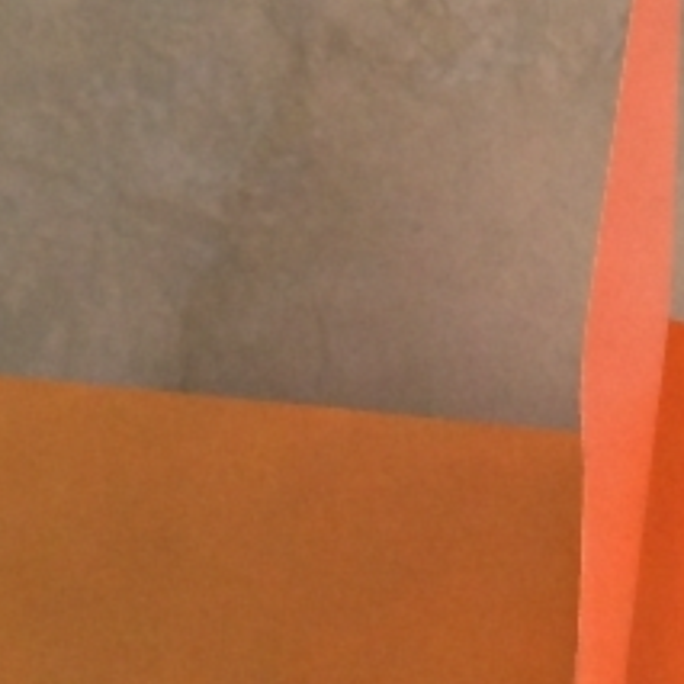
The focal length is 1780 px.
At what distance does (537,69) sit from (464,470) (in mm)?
77

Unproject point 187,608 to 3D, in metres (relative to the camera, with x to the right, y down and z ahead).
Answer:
(-0.025, 0.044, 0.296)

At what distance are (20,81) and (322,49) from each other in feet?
0.187

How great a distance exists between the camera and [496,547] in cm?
29.3

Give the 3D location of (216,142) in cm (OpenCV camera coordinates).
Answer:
(-2.3, -3.6, 32.7)

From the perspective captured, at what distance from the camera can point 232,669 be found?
0.291 m

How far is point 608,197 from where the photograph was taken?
0.401ft

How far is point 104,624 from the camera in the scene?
0.297 meters

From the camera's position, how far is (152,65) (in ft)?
1.095

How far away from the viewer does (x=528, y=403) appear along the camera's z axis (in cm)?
30.3

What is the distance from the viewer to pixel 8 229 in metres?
0.326

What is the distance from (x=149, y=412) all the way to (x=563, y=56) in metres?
0.099

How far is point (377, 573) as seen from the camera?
0.965 feet

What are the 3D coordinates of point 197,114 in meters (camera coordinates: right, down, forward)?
(-0.027, -0.042, 0.329)

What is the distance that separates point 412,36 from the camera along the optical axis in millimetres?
329
